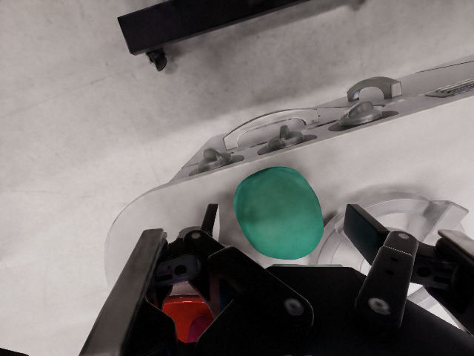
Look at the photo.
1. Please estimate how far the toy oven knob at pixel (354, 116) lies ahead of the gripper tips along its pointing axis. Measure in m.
approximately 0.069 m
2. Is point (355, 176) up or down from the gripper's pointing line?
up
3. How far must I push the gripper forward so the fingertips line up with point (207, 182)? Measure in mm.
approximately 26 mm
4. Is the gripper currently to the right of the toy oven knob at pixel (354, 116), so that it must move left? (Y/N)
N
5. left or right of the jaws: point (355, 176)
right
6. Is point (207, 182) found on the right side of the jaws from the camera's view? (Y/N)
N
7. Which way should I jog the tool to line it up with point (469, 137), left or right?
right
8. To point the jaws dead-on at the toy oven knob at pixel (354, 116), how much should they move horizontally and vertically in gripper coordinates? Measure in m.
0.079 m right, 0.061 m up
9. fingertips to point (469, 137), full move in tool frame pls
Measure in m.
0.150 m right, 0.048 m up, 0.026 m forward
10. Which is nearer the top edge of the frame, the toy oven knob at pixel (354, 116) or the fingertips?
the toy oven knob at pixel (354, 116)
